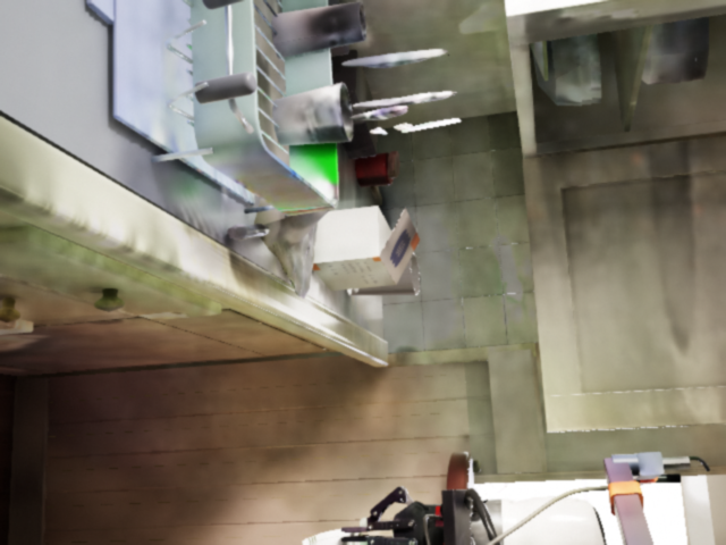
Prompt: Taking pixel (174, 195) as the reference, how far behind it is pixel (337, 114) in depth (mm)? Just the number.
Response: 173

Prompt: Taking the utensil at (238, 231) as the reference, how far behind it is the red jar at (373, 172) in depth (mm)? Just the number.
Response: 720

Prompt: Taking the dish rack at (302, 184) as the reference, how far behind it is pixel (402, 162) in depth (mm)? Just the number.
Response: 987

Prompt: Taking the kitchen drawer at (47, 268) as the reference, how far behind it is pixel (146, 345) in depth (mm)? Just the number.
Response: 706

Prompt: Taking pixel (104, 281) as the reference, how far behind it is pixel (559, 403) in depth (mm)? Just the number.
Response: 238

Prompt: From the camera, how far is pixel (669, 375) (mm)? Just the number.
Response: 1178

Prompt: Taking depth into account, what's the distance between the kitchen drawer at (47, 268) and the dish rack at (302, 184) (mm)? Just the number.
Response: 287

